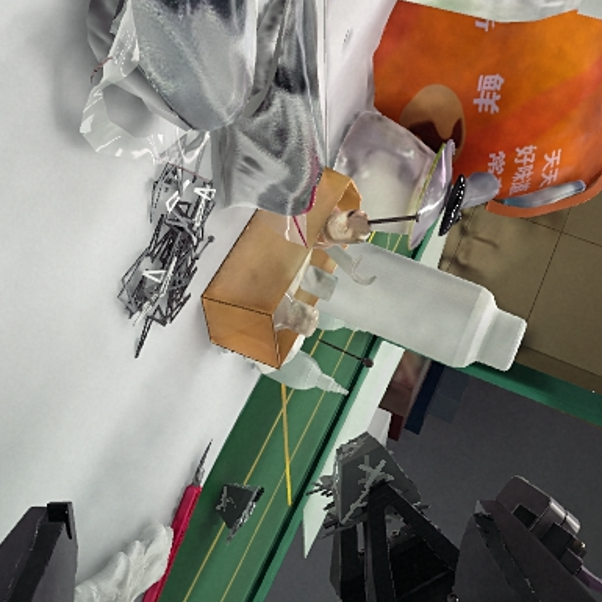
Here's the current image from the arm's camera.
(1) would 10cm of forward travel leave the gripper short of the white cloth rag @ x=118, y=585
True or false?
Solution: true
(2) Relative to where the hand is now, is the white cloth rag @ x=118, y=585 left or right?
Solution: left
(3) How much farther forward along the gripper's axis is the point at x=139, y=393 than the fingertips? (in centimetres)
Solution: 26.1cm
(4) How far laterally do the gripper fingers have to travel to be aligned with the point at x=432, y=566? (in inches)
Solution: right by 4.0in
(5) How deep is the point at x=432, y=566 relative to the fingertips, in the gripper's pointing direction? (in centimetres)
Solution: 21.7cm
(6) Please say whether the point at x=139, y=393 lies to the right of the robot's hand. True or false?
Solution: false
